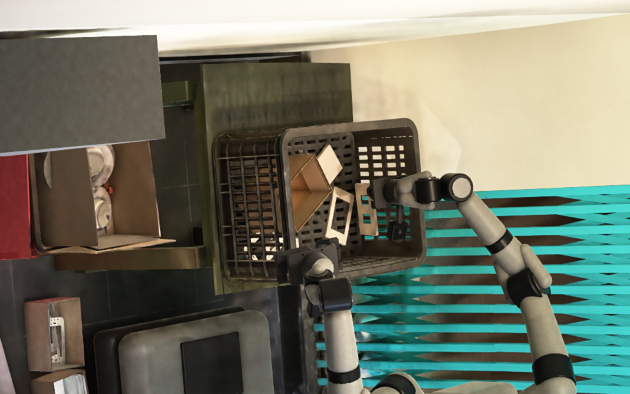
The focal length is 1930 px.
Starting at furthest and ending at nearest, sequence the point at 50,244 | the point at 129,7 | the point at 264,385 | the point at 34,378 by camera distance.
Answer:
the point at 264,385 > the point at 34,378 > the point at 50,244 > the point at 129,7

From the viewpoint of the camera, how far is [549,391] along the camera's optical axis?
13.569ft

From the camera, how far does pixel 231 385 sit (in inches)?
183.95

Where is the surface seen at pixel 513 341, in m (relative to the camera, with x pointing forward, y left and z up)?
(5.871, -0.603, -0.438)

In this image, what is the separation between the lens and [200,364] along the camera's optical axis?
4.594 meters

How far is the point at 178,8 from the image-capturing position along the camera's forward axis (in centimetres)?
279.1

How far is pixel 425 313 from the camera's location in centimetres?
486.3

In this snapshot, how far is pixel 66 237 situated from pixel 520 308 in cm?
101.4

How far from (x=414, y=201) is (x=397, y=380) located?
475 mm

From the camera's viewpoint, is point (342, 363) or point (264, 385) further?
point (264, 385)

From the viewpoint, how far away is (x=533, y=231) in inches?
181.92

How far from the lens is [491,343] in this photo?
4.739 meters

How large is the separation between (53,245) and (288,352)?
1098 mm

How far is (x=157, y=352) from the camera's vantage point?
449.6 cm

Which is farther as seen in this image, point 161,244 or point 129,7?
point 161,244

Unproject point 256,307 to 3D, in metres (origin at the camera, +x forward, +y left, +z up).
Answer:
(5.039, 0.153, -0.288)

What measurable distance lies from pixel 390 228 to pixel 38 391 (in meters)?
0.892
